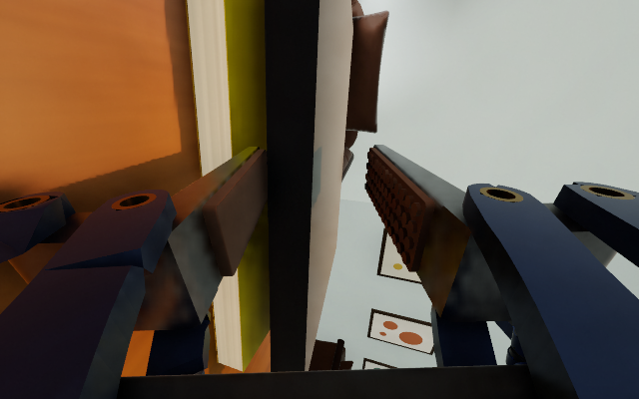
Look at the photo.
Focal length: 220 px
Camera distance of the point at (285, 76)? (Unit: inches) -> About 3.1 in
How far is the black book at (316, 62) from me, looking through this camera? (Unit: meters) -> About 0.075 m
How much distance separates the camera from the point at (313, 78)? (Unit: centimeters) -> About 7.6 cm
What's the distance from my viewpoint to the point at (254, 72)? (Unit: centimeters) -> About 9.9 cm
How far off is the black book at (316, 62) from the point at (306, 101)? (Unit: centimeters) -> About 1.3 cm
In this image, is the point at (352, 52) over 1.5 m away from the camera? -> No
